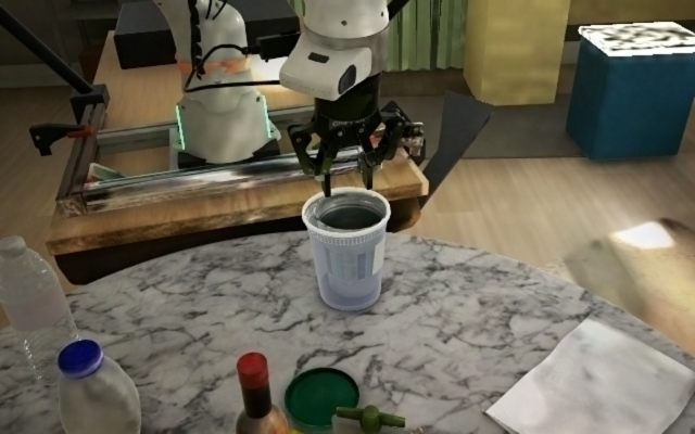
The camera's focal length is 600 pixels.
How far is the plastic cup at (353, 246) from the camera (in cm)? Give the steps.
Real span ≈ 9.9 cm
Endpoints: (313, 257), (385, 239)
Apparent span = √((385 − 313)² + (257 − 239)²) = 74 px
Distance from the camera = focal length × real span / apparent span = 600 × 9.9 / 74 = 80.3 cm
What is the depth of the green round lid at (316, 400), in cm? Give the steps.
Real span ≈ 8.9 cm
Endpoints: (292, 420), (348, 374)
Apparent span = √((348 − 292)² + (420 − 374)²) = 72 px
Distance from the camera = focal length × real span / apparent span = 600 × 8.9 / 72 = 74.2 cm
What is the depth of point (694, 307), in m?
1.882
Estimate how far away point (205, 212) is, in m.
0.962
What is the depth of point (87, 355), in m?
0.590
